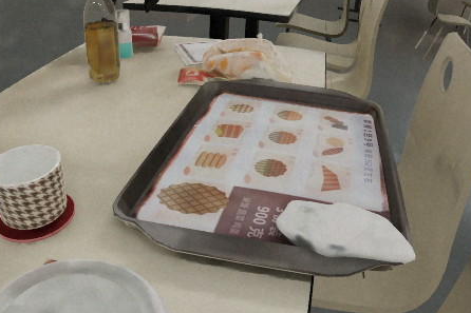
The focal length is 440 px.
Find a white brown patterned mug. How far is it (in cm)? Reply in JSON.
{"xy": [31, 200], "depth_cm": 38.3}
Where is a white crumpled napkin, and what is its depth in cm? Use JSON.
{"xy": [359, 235], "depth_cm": 36.0}
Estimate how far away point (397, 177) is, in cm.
47.1
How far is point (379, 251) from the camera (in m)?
0.356
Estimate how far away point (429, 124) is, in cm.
84.2
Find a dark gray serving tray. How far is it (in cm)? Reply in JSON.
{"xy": [170, 233], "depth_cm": 38.6}
